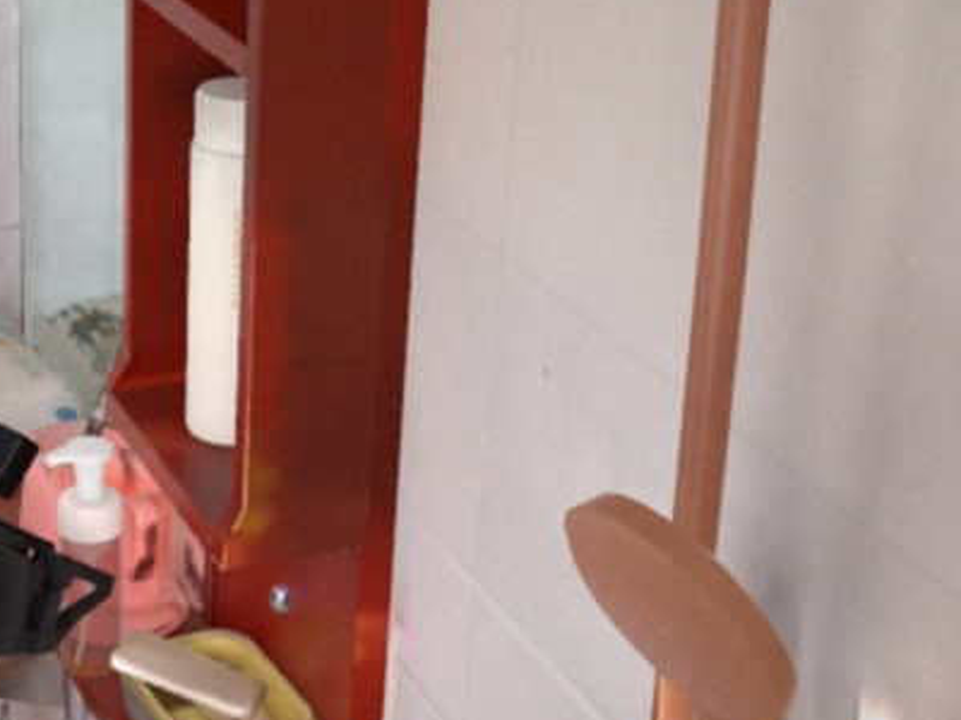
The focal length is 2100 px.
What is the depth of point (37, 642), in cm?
136.5
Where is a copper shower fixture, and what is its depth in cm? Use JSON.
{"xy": [633, 565], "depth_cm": 62.3}
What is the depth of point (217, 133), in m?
1.253
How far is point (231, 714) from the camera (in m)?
1.357
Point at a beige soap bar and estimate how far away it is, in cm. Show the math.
Pixel: (190, 675)
Edges: (120, 645), (260, 705)
Size in pixels = √((260 - 120)² + (705 - 645)²) = 152 px
Actual size ≈ 10.2 cm
Depth = focal length × actual size / size in pixels = 2100 × 10.2 / 152 = 140.9 cm
